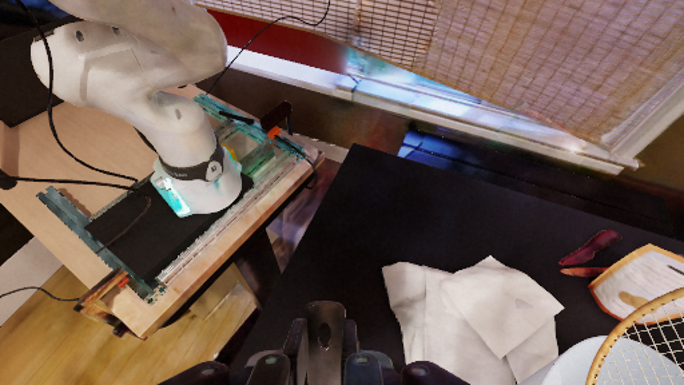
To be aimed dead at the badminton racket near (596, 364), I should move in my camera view down.
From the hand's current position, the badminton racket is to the right.
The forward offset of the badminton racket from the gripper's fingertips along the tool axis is 13.7 cm.
